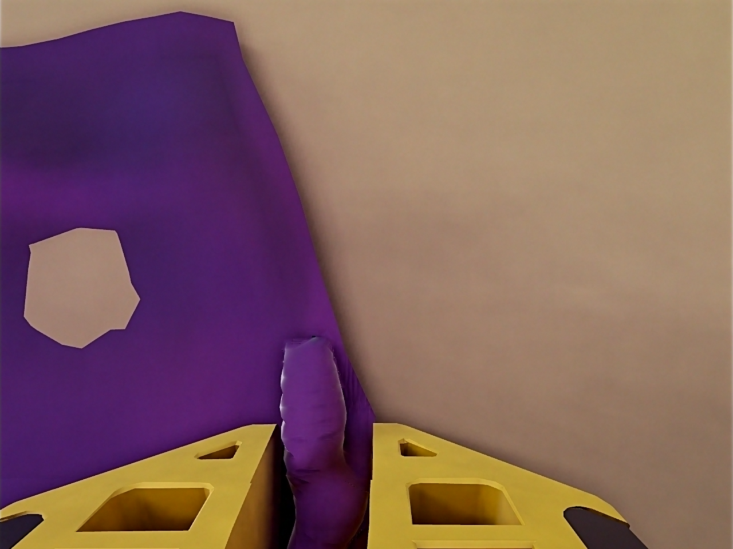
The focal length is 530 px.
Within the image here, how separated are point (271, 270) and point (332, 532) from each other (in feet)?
0.13

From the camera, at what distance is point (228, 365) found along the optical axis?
87mm

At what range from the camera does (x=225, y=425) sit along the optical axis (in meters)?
0.09

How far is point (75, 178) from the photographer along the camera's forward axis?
0.283 feet

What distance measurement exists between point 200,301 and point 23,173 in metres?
0.04

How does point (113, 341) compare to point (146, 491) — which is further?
point (113, 341)

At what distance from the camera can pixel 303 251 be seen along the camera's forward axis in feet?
0.27

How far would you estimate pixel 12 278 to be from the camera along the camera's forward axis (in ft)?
0.29

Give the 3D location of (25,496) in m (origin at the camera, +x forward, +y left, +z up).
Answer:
(0.084, 0.054, -0.035)

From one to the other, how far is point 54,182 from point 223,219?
1.12 inches

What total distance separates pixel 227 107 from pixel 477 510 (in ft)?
0.23

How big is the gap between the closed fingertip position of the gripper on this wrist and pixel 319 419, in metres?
0.01

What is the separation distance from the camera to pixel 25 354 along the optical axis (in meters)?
0.09

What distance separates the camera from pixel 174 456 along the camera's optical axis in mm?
68

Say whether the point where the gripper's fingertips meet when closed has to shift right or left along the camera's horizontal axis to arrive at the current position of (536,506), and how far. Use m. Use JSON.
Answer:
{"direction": "right", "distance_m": 0.024}

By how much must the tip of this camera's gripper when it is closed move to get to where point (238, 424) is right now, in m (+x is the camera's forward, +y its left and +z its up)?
(0.002, 0.015, 0.002)

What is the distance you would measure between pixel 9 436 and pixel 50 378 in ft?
0.04

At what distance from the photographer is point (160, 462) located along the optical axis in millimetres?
66

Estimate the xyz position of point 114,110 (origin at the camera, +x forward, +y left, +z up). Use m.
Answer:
(0.088, 0.042, 0.027)

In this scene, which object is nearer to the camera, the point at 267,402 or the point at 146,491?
the point at 146,491

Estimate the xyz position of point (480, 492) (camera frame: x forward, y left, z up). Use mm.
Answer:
(61, -13, -25)

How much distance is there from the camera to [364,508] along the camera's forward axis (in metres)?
0.07
